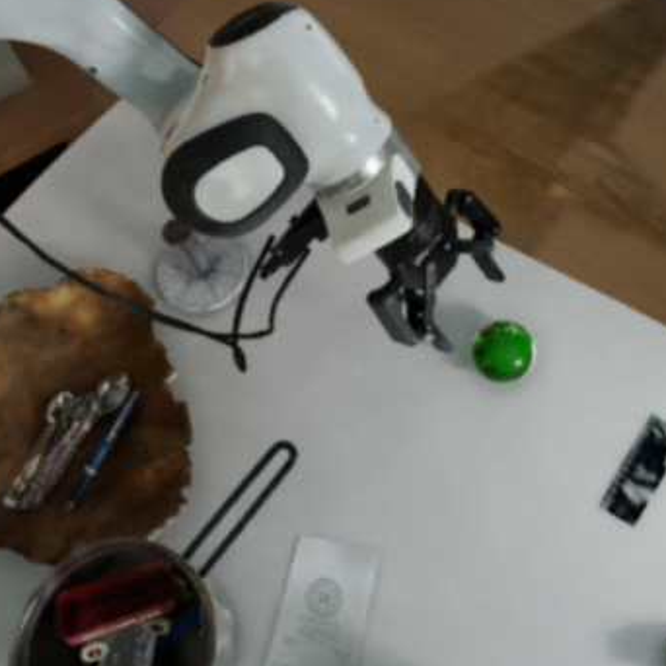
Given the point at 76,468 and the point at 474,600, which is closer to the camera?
the point at 474,600

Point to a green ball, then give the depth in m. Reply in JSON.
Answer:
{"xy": [515, 351], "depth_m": 0.736}

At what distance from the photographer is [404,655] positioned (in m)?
0.693

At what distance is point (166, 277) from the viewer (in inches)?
34.13

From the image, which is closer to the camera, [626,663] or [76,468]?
[626,663]

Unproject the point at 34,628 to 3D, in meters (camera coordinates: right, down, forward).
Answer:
(-0.250, 0.248, 0.656)

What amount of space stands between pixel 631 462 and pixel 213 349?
1.489 feet

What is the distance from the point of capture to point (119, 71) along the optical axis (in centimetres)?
61.7

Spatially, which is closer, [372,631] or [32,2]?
[32,2]

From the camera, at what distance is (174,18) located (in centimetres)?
203.3

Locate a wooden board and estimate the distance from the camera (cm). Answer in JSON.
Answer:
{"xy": [12, 388], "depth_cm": 81.8}

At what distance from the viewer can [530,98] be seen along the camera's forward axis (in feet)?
5.880

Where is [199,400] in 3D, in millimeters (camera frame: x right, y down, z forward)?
(-141, 71, 815)

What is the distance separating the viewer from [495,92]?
1812mm

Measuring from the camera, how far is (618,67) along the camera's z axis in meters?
1.795

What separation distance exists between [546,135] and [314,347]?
3.850 feet

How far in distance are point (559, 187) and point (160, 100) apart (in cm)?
125.1

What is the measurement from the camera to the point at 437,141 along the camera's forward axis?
177.9 centimetres

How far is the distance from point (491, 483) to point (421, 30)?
4.938ft
